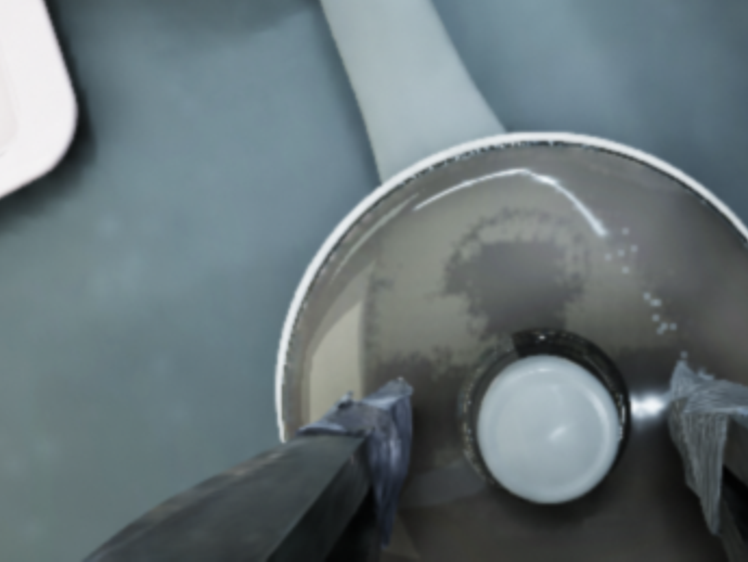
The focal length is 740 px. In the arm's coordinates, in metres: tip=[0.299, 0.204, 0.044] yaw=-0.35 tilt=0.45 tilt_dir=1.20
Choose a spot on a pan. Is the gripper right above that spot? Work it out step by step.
Pan: pixel (445, 111)
Where the gripper would land: (533, 387)
Offset right in the image ~ -0.017 m
Offset up in the image ~ 0.060 m
Image right, in the arm's axes = (cos(yaw), sin(yaw)) = (cos(-0.35), sin(-0.35)) = (0.939, -0.343)
Image up, in the arm's axes = (-sin(yaw), cos(yaw)) = (0.343, 0.939)
Move = offset right * image right + offset up * image up = -0.017 * (0.939, -0.343) + 0.060 * (0.343, 0.939) = (0.005, 0.062) m
Target = tip + move = (0.299, 0.204) + (0.005, 0.062) = (0.304, 0.266) m
Length of the move = sqrt(0.005**2 + 0.062**2) = 0.062 m
Lined up (within 0.02 m)? 0.062 >= 0.02, so no
